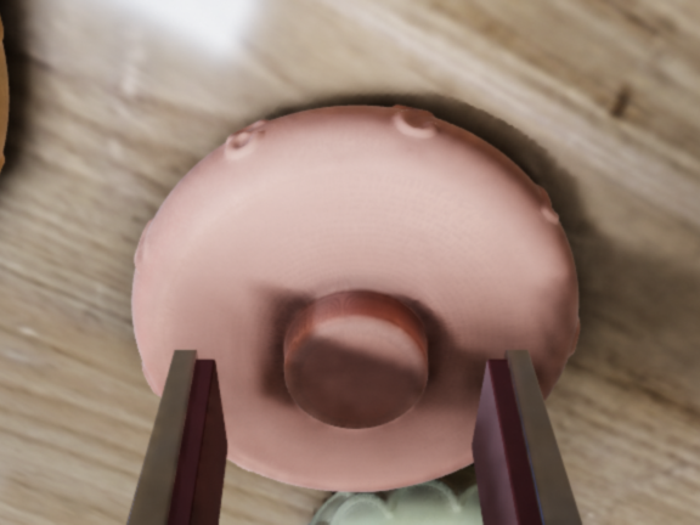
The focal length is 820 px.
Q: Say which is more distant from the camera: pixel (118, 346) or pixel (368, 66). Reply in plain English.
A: Looking at pixel (118, 346) and pixel (368, 66), the one further back is pixel (118, 346).
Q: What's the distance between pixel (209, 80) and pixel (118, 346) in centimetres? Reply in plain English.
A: Between pixel (209, 80) and pixel (118, 346), the distance is 6.3 centimeters.
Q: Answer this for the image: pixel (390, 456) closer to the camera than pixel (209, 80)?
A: no
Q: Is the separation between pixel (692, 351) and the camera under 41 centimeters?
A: yes
